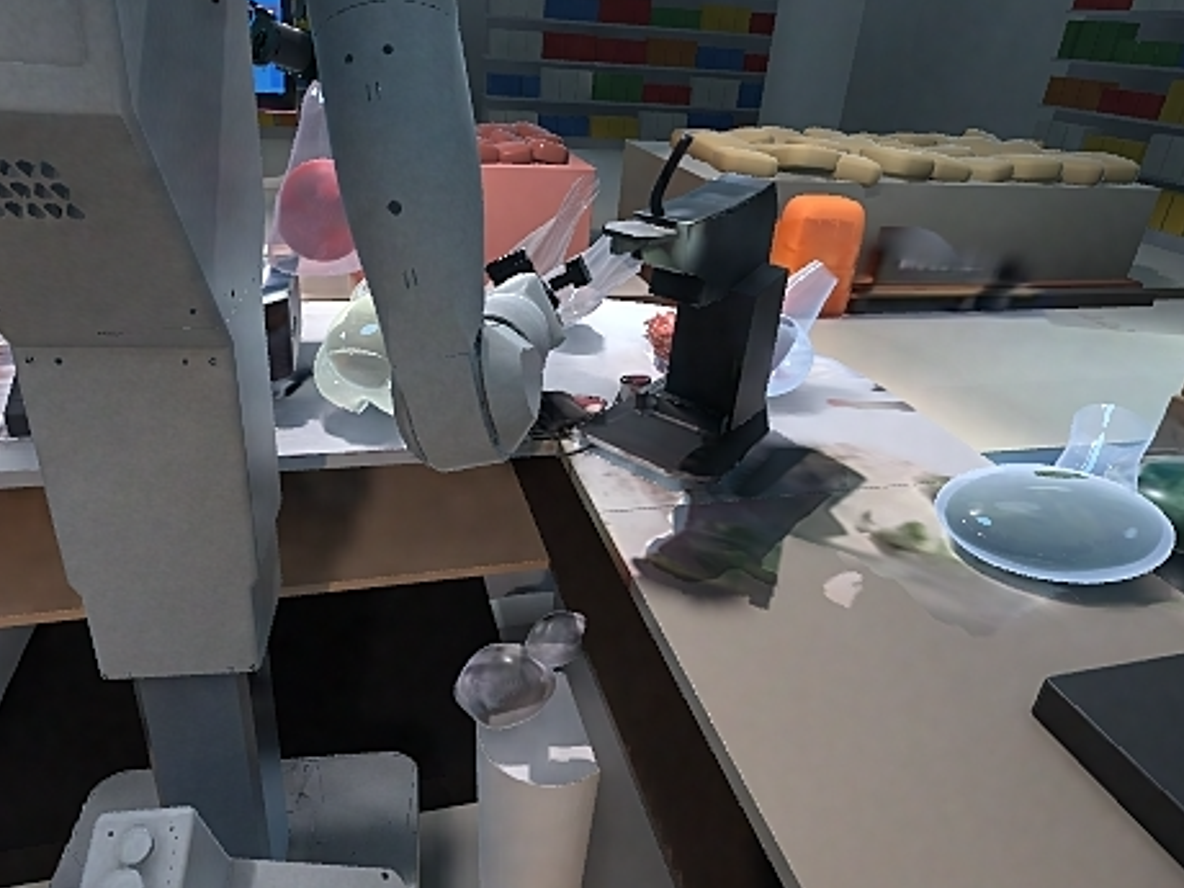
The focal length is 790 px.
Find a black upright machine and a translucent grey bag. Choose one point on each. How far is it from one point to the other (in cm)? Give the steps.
Black upright machine: at (716, 402), depth ≈ 117.2 cm
Translucent grey bag: at (490, 688), depth ≈ 109.4 cm
Difference in the image plane ≈ 51.2 cm
Depth difference = 117.2 - 109.4 = 7.8 cm
Straight-line distance = √(difference in the image plane² + depth difference²) = √(51.2² + 7.8²) = 51.8 cm
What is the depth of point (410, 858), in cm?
116.1
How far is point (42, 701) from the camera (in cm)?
155.1
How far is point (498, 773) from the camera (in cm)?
108.3
